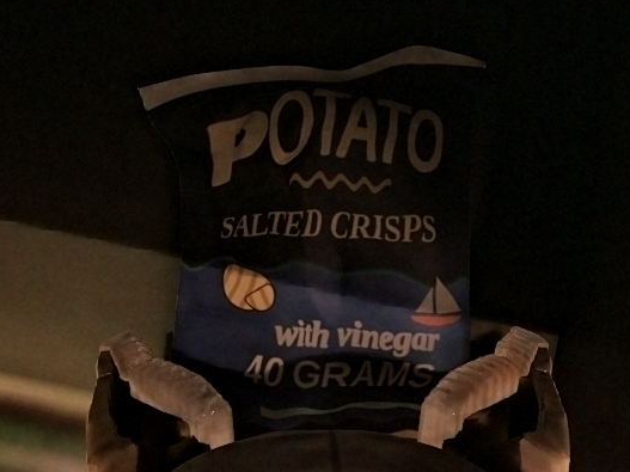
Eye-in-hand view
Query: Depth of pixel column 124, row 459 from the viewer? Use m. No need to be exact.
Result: 0.09m
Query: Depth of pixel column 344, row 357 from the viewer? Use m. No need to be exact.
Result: 0.17m
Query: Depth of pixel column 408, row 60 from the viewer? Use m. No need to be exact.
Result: 0.18m
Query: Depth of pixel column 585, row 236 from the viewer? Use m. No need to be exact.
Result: 0.21m
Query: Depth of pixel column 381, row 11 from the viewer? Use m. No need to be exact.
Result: 0.22m
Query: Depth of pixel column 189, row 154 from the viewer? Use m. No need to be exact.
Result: 0.18m
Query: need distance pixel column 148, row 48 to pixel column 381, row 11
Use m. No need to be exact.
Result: 0.12m
